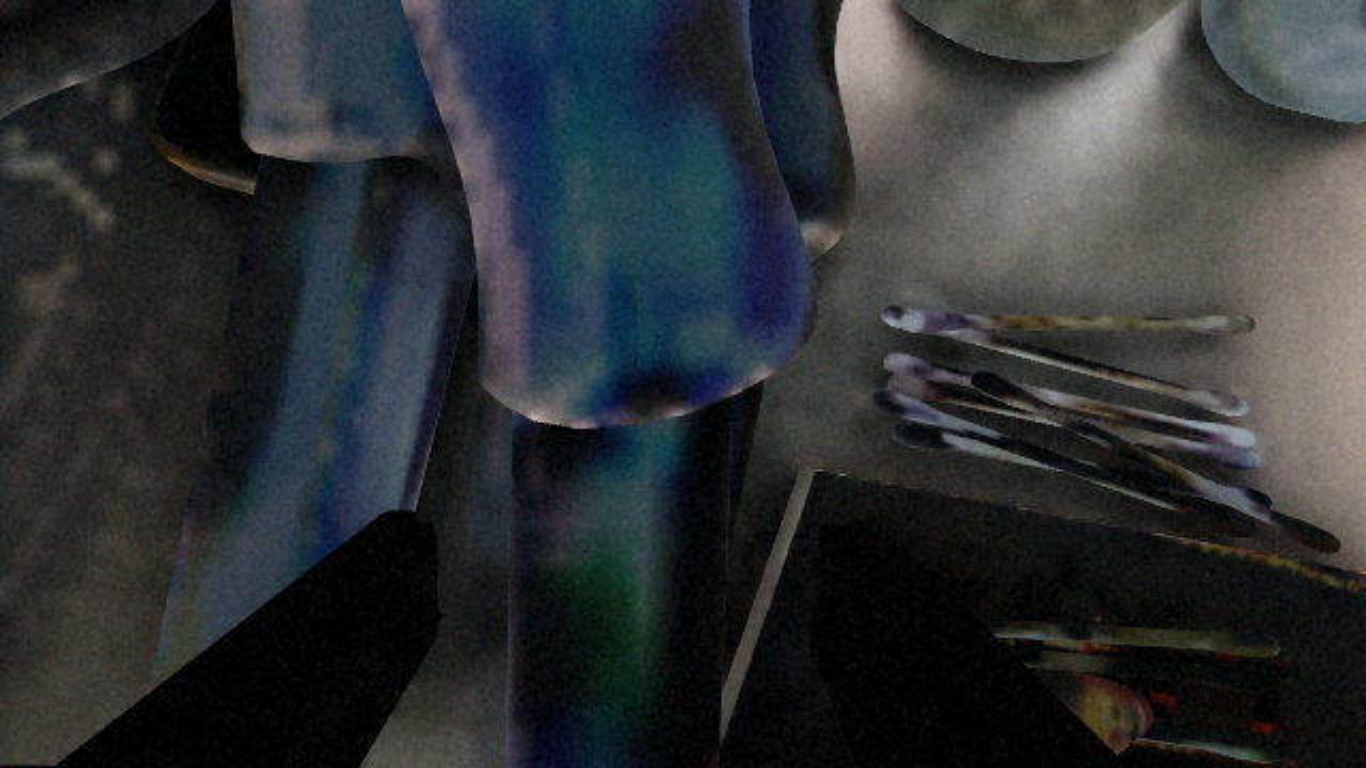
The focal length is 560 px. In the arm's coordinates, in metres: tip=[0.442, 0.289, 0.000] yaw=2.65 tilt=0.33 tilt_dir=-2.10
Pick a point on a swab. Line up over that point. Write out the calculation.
Swab: pixel (1219, 451)
Where the gripper would land: (636, 565)
Error right in the image ~ 0.111 m
Error up in the image ~ 0.019 m
Image right, in the arm's axes = (cos(yaw), sin(yaw)) = (cos(2.65), sin(2.65)) = (-0.882, 0.472)
Image up, in the arm's axes = (-sin(yaw), cos(yaw)) = (-0.472, -0.882)
Move = error right * image right + error up * image up = 0.111 * (-0.882, 0.472) + 0.019 * (-0.472, -0.882) = (-0.107, 0.036) m
Goal = tip + move = (0.442, 0.289) + (-0.107, 0.036) = (0.335, 0.325) m
Distance to move = sqrt((-0.107)**2 + 0.036**2) = 0.113 m
Lined up to begin with (within 0.02 m)? 0.113 >= 0.02, so no
